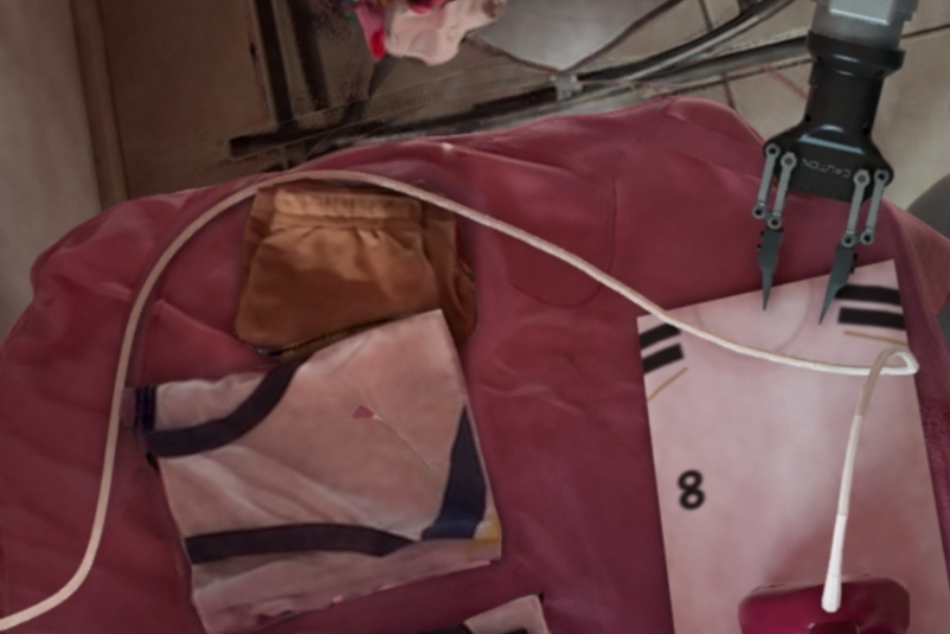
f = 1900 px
1. What is the width of the folded pale pink shirt @ (277, 525)?
0.22 m.
2. between the cord and the folded pale pink shirt @ (277, 525) which is further from camera
The folded pale pink shirt.
3. How far do you reckon the folded pale pink shirt @ (277, 525) is from the cord @ (873, 372)?
0.46 m.
